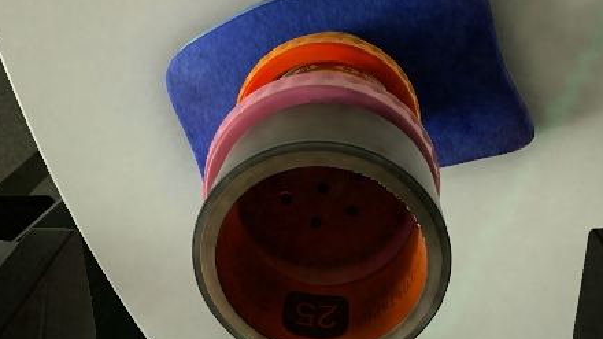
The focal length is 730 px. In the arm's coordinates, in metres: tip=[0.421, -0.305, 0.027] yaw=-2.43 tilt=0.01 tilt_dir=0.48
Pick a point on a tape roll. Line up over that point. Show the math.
Tape roll: at (365, 320)
Spot straight below the gripper: (337, 173)
Gap right in the picture: about 0.006 m
Gap up in the picture: about -0.021 m
Picture right, in the arm's axes = (cos(yaw), sin(yaw)) = (cos(-2.43), sin(-2.43)) = (-0.757, -0.653)
Picture up, in the arm's axes = (-sin(yaw), cos(yaw)) = (0.653, -0.757)
Move = gap right * picture right + gap up * picture up = 0.006 * (-0.757, -0.653) + (-0.021) * (0.653, -0.757) = (-0.018, 0.012) m
Goal = tip + move = (0.421, -0.305) + (-0.018, 0.012) = (0.403, -0.293) m
Distance to move = sqrt((-0.018)^2 + 0.012^2) = 0.022 m
Lined up before the move (within 0.02 m)? 0.022 >= 0.02, so no
